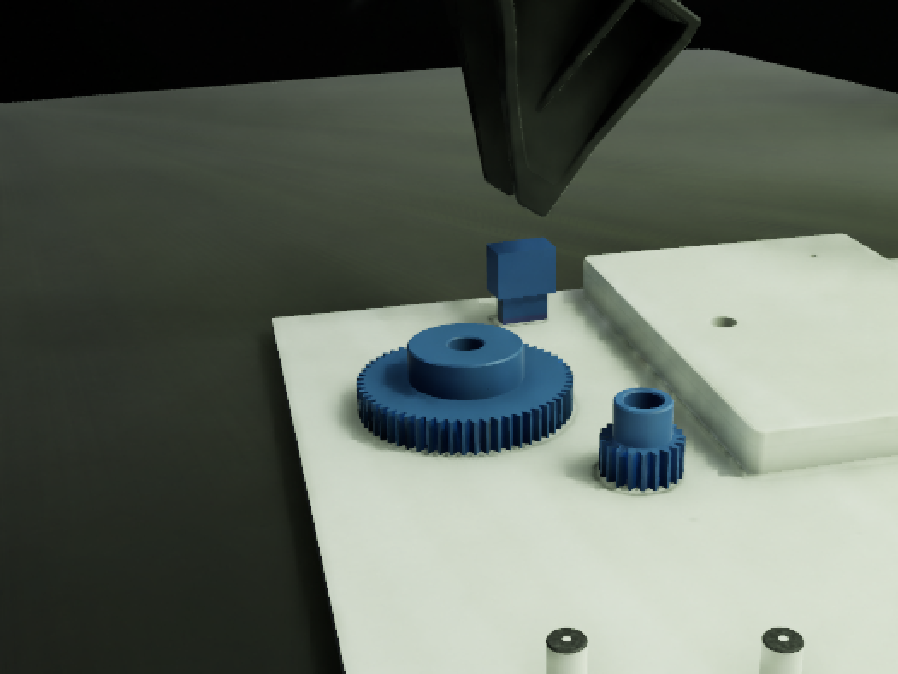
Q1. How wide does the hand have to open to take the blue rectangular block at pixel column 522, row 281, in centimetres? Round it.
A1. 2 centimeters.

